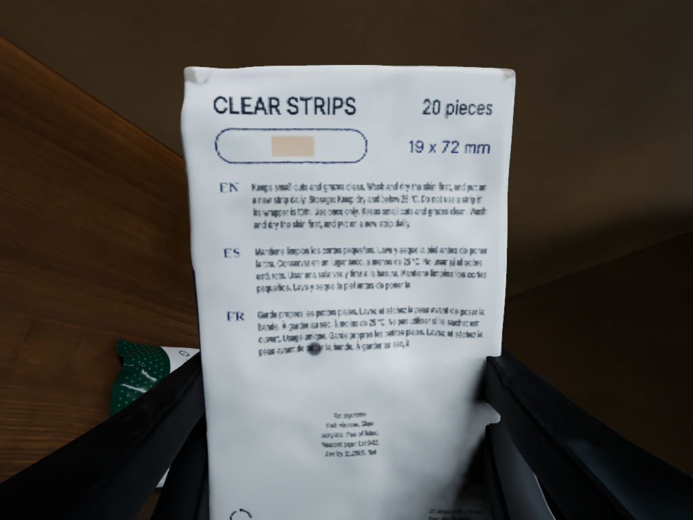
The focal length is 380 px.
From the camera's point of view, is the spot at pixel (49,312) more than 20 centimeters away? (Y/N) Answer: Y
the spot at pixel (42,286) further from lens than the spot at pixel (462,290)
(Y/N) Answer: Y
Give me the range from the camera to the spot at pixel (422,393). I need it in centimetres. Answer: It's roughly 8.4 centimeters from the lens.
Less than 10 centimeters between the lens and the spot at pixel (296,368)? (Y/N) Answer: Y
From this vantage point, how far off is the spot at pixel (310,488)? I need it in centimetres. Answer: 8.5 centimeters from the camera.
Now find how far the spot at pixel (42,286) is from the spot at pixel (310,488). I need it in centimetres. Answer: 34.1 centimeters or so.
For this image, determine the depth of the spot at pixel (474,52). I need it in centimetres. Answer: Estimated at 44.6 centimeters.
